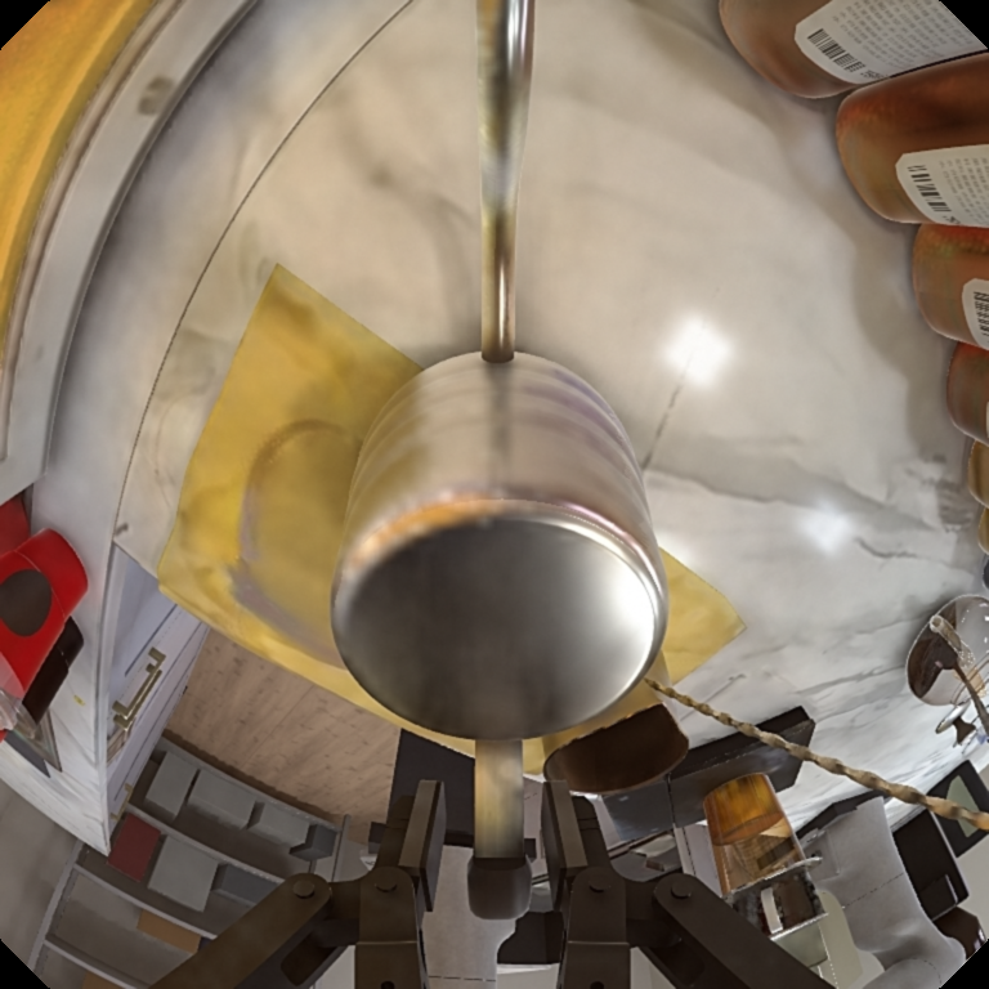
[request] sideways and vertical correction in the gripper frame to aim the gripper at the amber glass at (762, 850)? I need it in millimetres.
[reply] right 200 millimetres; down 180 millimetres
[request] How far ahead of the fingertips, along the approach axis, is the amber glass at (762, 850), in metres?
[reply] 0.094 metres
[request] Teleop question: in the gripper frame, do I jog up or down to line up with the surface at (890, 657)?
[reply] down
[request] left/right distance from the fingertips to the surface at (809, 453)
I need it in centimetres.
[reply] right 15.9 centimetres
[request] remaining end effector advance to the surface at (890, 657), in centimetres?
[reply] 15.5 centimetres
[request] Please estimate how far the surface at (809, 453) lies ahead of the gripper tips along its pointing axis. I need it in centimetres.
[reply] 9.1 centimetres
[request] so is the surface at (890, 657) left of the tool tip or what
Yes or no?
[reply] no
